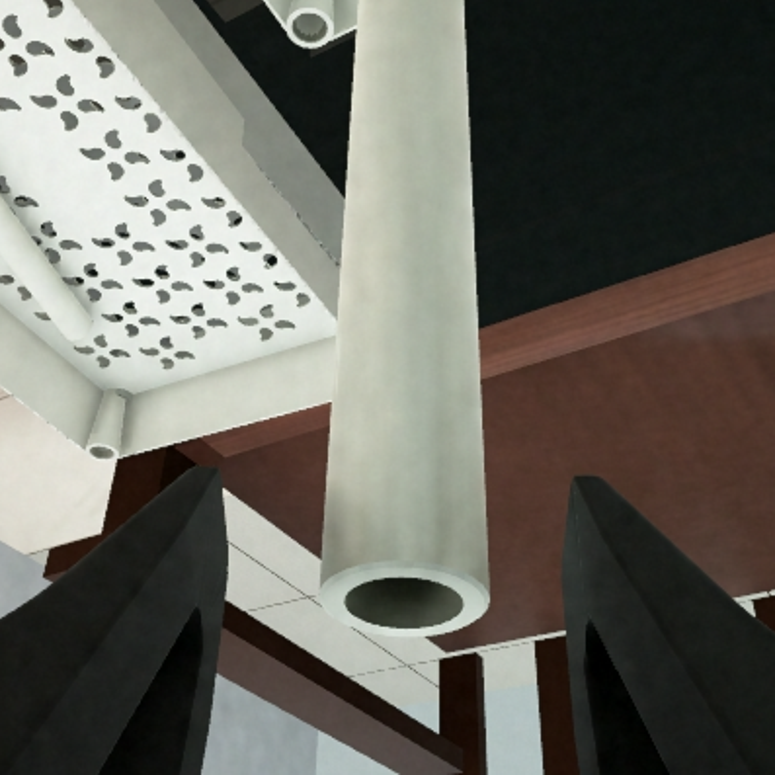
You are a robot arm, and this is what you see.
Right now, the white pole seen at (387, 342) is 1.9 cm from the gripper tips.
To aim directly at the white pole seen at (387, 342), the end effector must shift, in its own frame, up.
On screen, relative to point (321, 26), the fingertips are lower.
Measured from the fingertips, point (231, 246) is 41.9 cm away.
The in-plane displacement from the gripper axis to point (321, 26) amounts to 3.4 cm left and 4.2 cm down.
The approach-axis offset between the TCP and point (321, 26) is 33.8 cm.
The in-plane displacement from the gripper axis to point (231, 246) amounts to 8.4 cm left and 16.3 cm down.
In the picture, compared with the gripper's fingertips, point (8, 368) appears higher.
